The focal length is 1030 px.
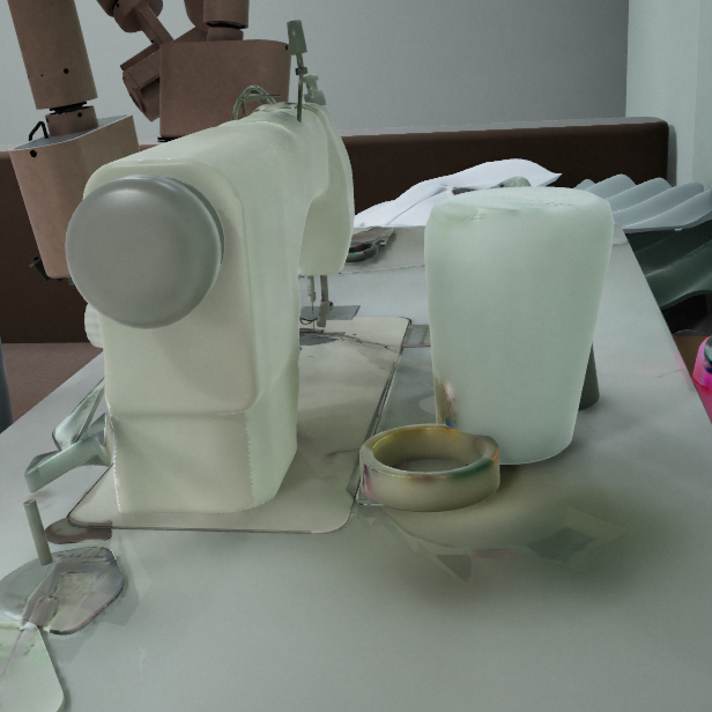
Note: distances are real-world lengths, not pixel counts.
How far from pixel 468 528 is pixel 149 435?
0.204 m

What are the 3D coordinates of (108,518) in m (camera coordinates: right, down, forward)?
(-0.157, 0.103, 0.650)

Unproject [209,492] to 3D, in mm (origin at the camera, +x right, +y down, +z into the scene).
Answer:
(-92, 86, 643)

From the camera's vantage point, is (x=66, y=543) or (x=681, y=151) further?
(x=681, y=151)

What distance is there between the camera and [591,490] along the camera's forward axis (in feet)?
2.149

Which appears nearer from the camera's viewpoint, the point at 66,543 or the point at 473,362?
the point at 66,543

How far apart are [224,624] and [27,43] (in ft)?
1.496

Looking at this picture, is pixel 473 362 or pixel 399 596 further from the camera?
pixel 473 362

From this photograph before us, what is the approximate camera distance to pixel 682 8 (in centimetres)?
214.2

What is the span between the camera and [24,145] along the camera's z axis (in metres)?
0.745

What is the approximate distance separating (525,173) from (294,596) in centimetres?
163.3

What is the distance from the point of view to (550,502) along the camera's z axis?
0.642 meters

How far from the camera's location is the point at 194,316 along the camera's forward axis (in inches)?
23.74

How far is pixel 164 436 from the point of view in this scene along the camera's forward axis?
2.085 ft

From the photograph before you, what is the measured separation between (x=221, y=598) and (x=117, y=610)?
5.5 centimetres

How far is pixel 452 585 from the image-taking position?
0.553m

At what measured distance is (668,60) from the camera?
2328mm
